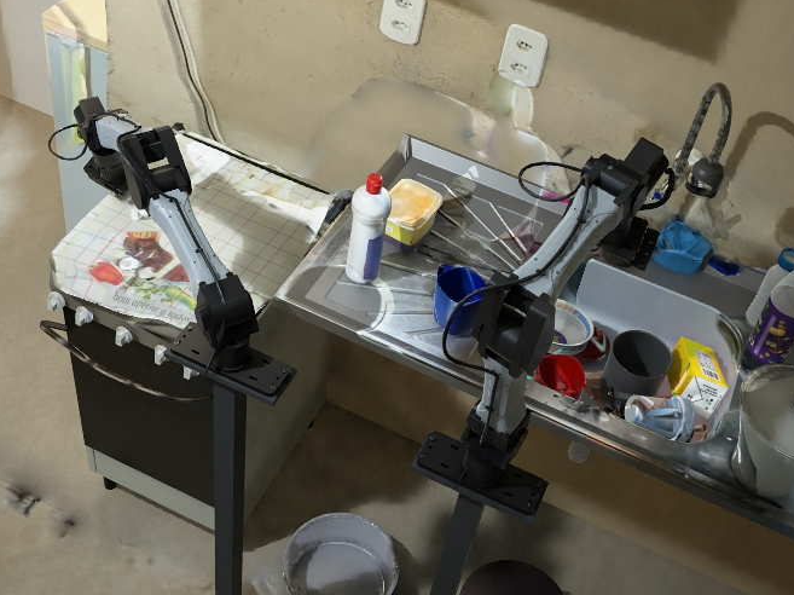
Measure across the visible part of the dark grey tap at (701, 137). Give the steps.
Actual size ≈ 18.9 cm
Endpoints: (694, 195), (708, 87)
Size in the image = √((708 - 694)² + (195 - 87)²) = 109 px
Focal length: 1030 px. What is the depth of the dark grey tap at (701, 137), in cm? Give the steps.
Depth = focal length × actual size / size in the image = 1030 × 18.9 / 109 = 178.6 cm
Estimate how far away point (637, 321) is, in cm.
209.9
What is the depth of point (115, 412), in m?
2.299
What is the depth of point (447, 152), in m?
2.188
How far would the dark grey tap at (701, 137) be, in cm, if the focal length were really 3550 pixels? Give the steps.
Depth = focal length × actual size / size in the image = 3550 × 18.9 / 109 = 615.6 cm
